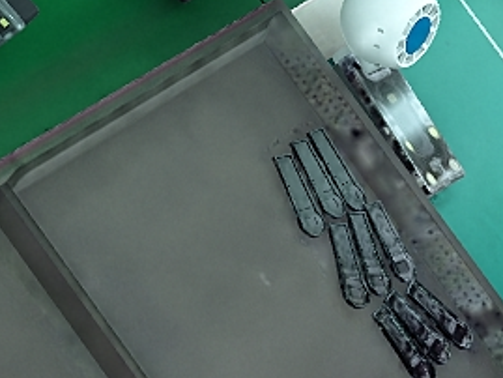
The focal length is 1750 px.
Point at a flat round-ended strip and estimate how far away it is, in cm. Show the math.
Location: (316, 135)
Endpoints: (315, 129), (362, 211)
Apparent size = √((362 − 315)² + (211 − 129)²) = 95 px
Physical size ≈ 6.0 cm
Depth = focal length × physical size / apparent size = 1750 × 6.0 / 95 = 110.5 cm
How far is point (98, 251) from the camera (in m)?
0.96
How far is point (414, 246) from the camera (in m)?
1.12
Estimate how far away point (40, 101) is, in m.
1.01
